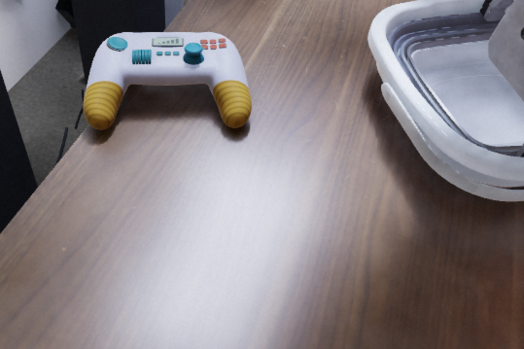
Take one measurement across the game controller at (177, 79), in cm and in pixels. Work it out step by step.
Real size ~ 15.0 cm
Edges: (87, 81), (246, 79)
Apparent size = sqrt((246 - 87)**2 + (81 - 79)**2) = 159 px
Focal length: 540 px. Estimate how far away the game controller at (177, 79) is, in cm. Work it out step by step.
Depth = focal length * real size / apparent size = 540 * 15.0 / 159 = 50.9 cm
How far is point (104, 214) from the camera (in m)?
0.45
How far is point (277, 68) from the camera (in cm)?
59.2
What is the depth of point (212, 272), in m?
0.42
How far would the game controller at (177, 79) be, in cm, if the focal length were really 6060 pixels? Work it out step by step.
Depth = focal length * real size / apparent size = 6060 * 15.0 / 159 = 571.7 cm
